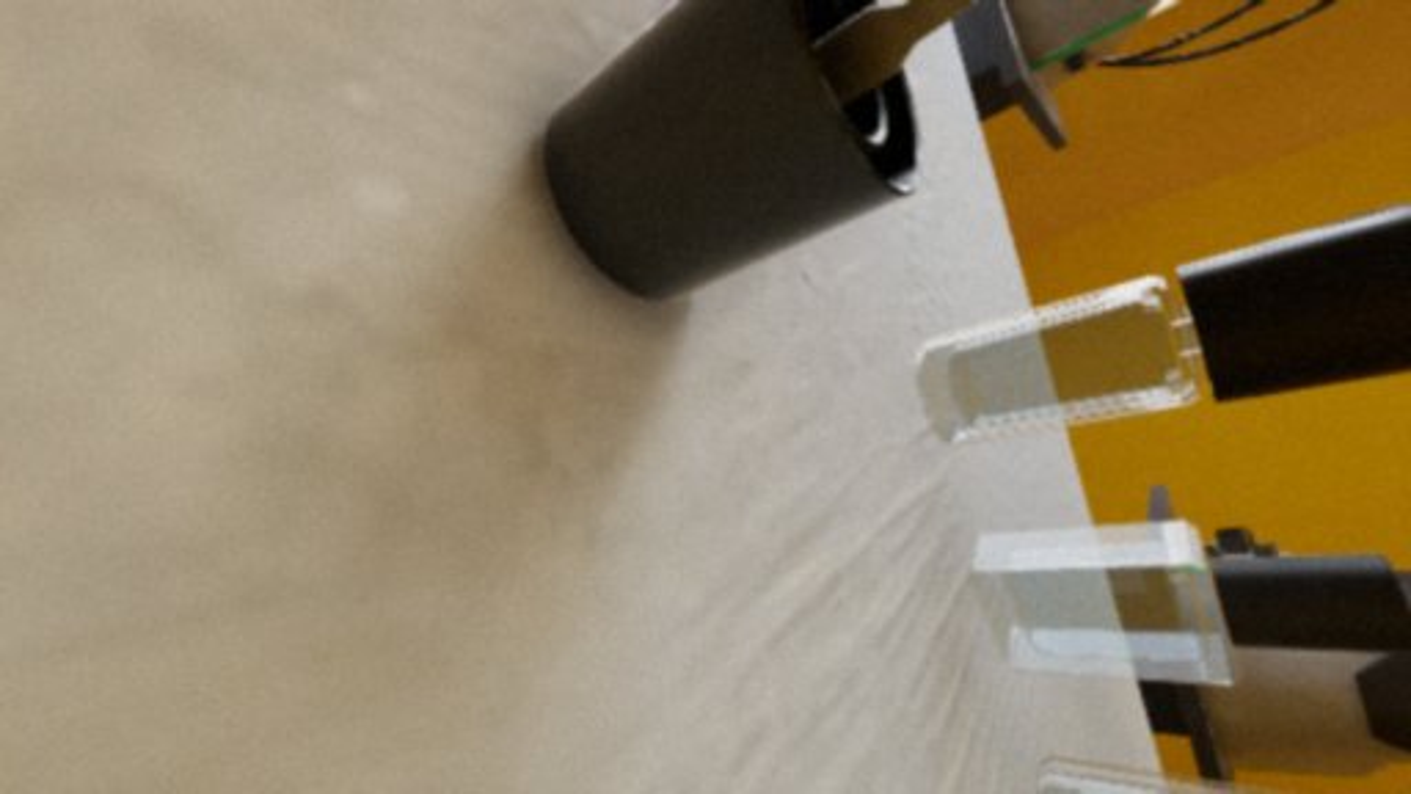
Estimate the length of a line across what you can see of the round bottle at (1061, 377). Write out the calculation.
True span ≈ 3.0 cm
Edges: (1047, 306), (1071, 426)
Span in the image = √((1071 - 1047)² + (426 - 306)²) = 122 px
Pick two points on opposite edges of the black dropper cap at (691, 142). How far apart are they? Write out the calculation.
True span ≈ 4.5 cm
Edges: (556, 204), (925, 37)
Span in the image = √((925 - 556)² + (204 - 37)²) = 405 px
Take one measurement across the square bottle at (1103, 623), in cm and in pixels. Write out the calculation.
True span ≈ 3.9 cm
Edges: (1096, 526), (1107, 678)
Span in the image = √((1107 - 1096)² + (678 - 526)²) = 152 px
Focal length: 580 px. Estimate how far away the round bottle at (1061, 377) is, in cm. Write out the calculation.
Depth = focal length × true span / span in the image = 580 × 3.0 / 122 = 14.3 cm
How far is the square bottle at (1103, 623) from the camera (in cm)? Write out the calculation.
Depth = focal length × true span / span in the image = 580 × 3.9 / 152 = 14.9 cm
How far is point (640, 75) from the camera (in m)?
0.063
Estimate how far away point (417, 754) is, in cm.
5.0
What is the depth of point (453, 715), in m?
0.053
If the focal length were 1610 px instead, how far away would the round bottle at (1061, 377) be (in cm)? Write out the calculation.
Depth = focal length × true span / span in the image = 1610 × 3.0 / 122 = 39.6 cm
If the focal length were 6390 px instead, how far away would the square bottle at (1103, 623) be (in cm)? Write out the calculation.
Depth = focal length × true span / span in the image = 6390 × 3.9 / 152 = 164.0 cm
